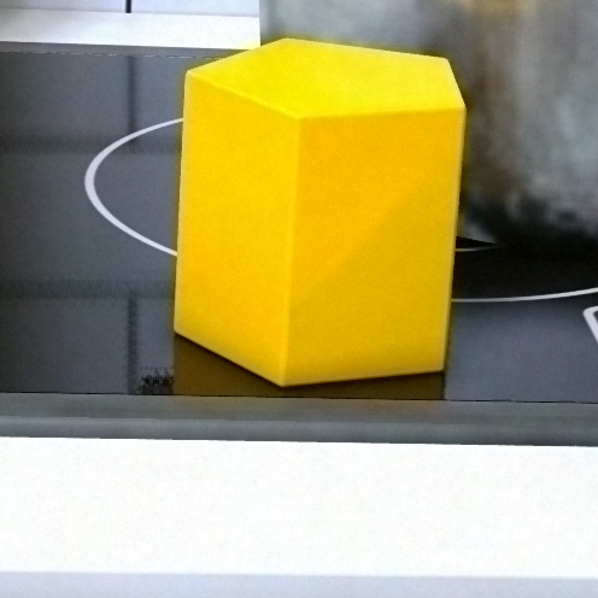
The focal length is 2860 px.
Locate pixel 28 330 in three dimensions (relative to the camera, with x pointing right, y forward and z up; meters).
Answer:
(-0.039, 0.416, -0.005)

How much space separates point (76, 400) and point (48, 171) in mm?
103

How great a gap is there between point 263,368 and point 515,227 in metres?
0.07

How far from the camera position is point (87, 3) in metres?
0.60

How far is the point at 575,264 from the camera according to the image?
1.505ft

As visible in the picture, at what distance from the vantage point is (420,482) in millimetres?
381

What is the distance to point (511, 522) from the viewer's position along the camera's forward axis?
1.215 ft

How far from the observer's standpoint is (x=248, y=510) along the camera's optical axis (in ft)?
1.21

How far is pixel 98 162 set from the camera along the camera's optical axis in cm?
49.5

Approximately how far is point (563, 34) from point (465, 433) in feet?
0.25

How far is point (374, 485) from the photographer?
37.9 centimetres

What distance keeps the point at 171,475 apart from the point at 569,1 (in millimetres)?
107

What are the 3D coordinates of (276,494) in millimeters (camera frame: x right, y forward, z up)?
(-3, 374, -26)

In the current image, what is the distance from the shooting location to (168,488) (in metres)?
0.37
